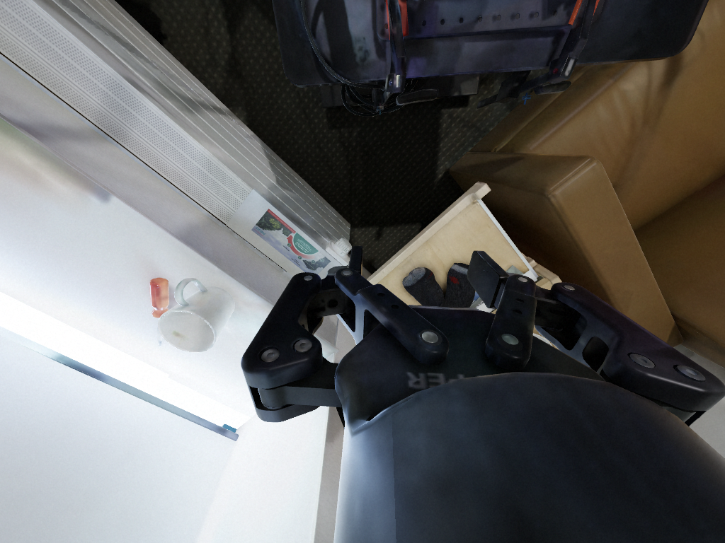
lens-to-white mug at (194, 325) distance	47.3 centimetres.
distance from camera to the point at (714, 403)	6.7 centimetres.
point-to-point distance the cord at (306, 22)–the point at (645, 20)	47.7 centimetres.
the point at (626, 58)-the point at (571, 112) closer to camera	The point at (626, 58).
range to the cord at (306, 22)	31.7 centimetres.
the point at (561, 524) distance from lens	2.5 centimetres.
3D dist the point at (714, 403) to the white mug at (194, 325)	59.9 centimetres.
